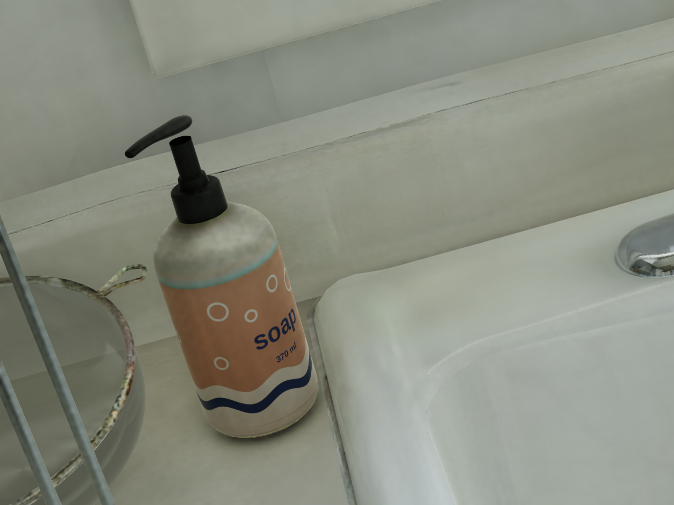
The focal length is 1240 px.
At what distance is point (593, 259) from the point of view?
0.753 m

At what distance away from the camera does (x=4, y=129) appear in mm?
798

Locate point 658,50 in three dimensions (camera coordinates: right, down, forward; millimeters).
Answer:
(212, -133, 814)

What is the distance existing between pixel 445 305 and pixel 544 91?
0.161 m

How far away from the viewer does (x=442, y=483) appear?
1.968ft

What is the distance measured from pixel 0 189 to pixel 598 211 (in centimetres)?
39.2

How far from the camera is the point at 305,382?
678mm

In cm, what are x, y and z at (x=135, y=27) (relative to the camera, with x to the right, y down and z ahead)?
(-12.7, -14.2, 78.0)

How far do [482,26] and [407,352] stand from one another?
23.7cm

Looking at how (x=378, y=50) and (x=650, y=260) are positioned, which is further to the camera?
(x=378, y=50)

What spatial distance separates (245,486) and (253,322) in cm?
8.6

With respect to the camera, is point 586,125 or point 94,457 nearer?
point 94,457

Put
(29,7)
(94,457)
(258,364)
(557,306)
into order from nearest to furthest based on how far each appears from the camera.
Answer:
(94,457), (258,364), (557,306), (29,7)

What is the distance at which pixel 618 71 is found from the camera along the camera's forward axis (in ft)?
2.628

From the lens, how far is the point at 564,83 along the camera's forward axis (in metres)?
0.802

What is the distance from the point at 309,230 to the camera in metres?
0.813

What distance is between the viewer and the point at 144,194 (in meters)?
0.799

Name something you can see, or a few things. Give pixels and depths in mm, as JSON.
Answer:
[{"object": "soap bottle", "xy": [229, 284], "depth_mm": 632}]
